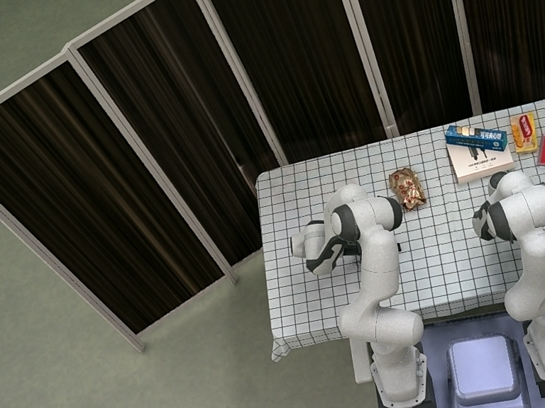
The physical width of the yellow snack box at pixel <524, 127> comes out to 0.08 m.
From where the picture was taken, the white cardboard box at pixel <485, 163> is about 3.51 m away.
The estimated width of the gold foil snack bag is 0.10 m.
